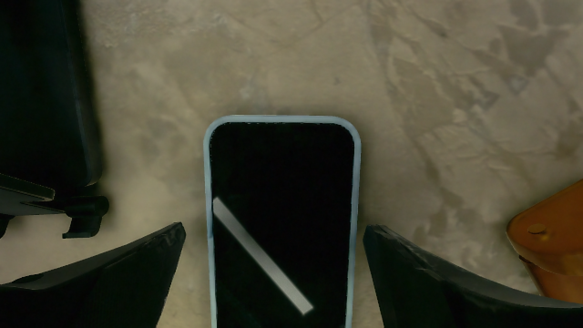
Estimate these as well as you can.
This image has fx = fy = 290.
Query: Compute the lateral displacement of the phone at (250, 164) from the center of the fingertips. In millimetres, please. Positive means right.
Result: -14
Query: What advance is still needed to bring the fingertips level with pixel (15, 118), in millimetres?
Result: 34
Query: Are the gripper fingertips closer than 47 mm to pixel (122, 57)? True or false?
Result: false
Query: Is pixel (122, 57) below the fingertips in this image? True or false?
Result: false
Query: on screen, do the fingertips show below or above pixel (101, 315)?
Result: above
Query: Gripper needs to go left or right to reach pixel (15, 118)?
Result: left
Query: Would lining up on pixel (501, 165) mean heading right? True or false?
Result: true
